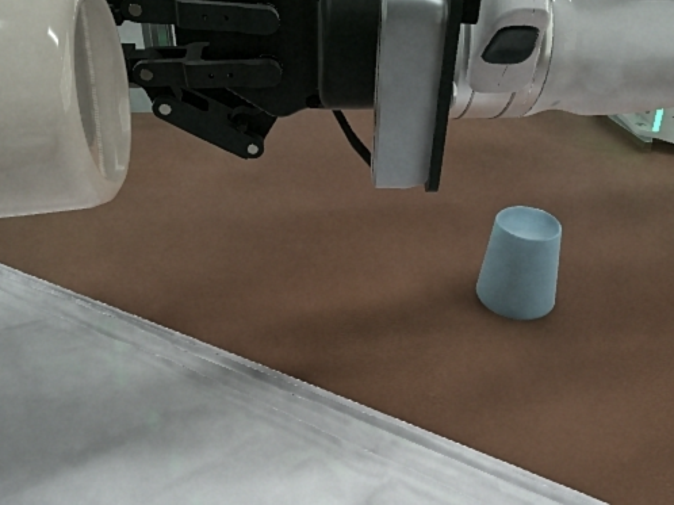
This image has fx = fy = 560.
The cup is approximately 6.5 centimeters in width.
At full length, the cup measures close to 10.2 centimeters.
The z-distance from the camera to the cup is 48.6 centimeters.
